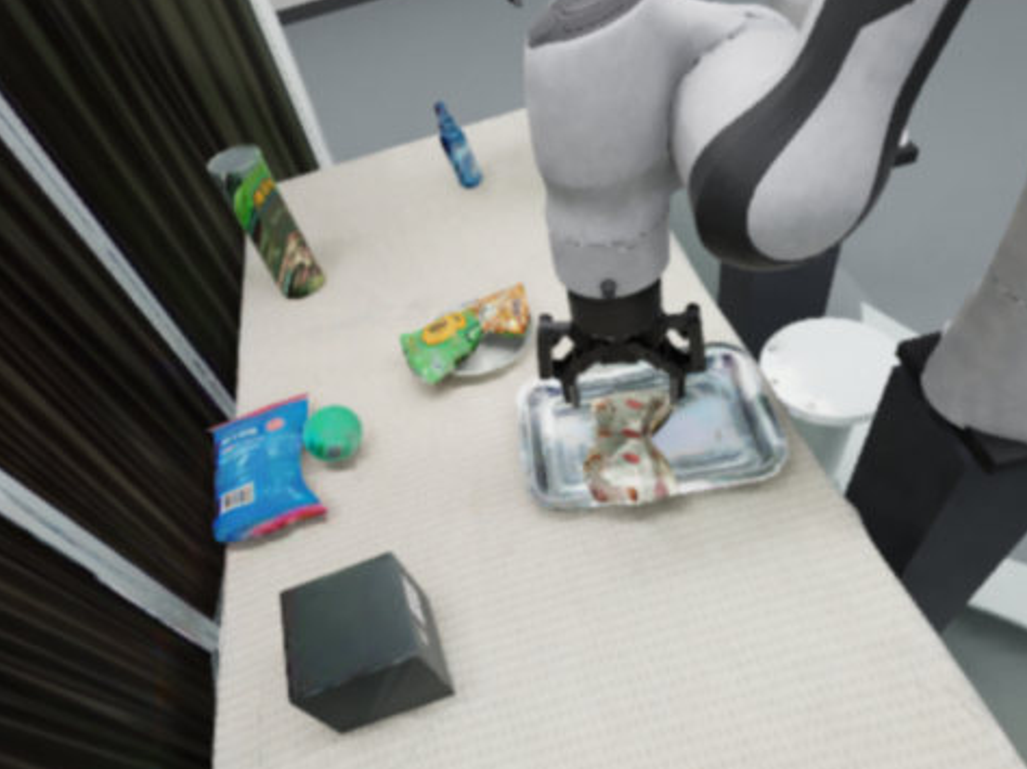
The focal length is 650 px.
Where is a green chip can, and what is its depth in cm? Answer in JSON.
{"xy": [274, 222], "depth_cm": 87.8}
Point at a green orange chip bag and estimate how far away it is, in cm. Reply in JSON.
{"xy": [427, 345], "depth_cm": 78.0}
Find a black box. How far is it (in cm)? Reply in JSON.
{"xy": [349, 622], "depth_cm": 52.2}
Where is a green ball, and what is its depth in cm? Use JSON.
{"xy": [339, 442], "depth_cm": 71.8}
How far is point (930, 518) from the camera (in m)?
0.705
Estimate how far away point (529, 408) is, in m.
0.740
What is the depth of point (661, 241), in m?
0.451
